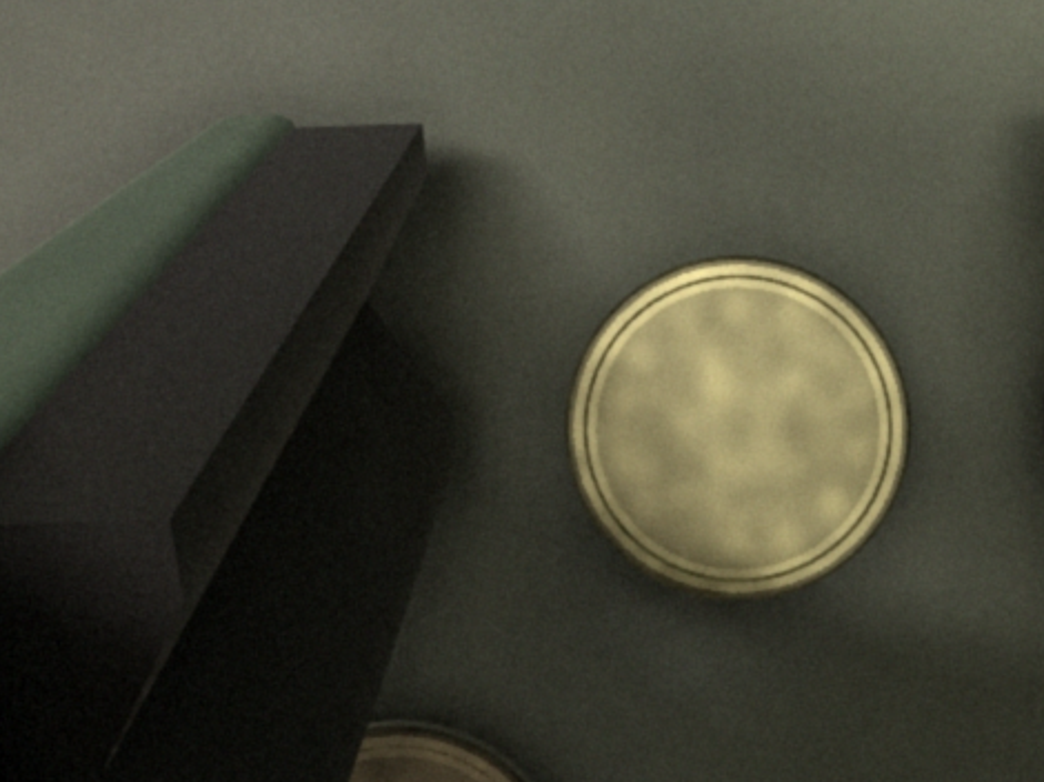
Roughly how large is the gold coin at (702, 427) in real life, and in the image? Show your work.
Physical size ≈ 2.2 cm
Endpoints: (564, 427), (910, 427)
Apparent size = 910 − 564 = 346 px
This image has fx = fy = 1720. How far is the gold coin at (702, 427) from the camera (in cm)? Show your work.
Depth = focal length × physical size ÷ apparent size = 1720 × 2.2 ÷ 346 = 10.9 cm
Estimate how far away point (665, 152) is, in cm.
11.3
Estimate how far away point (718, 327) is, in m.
0.112
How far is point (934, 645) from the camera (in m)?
0.115
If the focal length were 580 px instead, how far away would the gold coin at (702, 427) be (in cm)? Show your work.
Depth = focal length × physical size ÷ apparent size = 580 × 2.2 ÷ 346 = 3.7 cm
